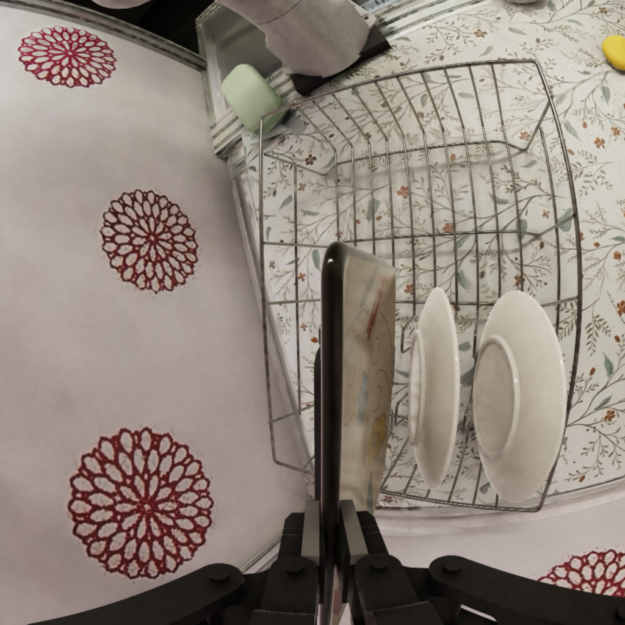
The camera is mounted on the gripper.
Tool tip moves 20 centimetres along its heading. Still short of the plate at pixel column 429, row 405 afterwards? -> no
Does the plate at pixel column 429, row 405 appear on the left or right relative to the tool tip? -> right
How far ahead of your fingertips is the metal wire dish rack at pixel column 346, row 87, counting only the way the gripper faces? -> 0.147 metres
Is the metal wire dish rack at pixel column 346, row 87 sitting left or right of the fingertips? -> right
